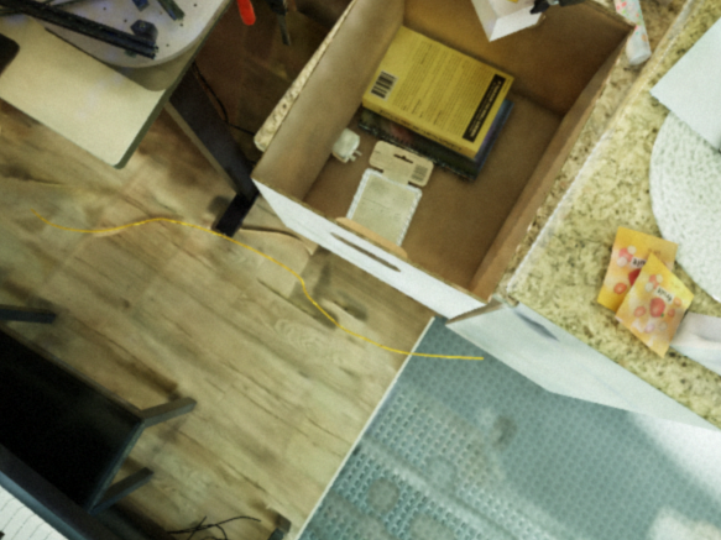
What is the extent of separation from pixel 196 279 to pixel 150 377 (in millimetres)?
335

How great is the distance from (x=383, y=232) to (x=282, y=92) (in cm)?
113.6

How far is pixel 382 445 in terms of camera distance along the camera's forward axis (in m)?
1.662

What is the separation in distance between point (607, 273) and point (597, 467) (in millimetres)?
1142

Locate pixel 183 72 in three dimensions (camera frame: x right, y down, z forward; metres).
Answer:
(-0.289, -0.322, 0.897)

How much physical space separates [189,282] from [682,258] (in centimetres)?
139.3

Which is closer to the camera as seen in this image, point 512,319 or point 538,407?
point 512,319

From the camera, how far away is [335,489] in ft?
5.395

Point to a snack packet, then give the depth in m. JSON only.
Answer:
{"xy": [658, 288], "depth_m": 0.727}

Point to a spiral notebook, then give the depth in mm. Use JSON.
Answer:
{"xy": [426, 145], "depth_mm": 898}

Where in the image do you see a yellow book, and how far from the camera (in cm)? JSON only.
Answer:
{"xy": [413, 63], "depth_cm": 88.5}

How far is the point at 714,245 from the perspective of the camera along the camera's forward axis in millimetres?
762

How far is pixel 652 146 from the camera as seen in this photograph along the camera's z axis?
788 millimetres

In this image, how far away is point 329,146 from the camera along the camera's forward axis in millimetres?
885

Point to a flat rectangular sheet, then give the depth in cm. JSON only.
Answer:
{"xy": [698, 85], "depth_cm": 79.2}

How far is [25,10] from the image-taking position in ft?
2.799

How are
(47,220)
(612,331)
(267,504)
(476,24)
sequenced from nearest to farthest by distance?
(612,331)
(476,24)
(267,504)
(47,220)

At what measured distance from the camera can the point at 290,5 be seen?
1.730m

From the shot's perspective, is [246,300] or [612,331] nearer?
[612,331]

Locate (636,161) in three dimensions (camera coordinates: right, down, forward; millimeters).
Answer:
(393, -155, 785)

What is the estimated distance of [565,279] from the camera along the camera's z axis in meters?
0.762
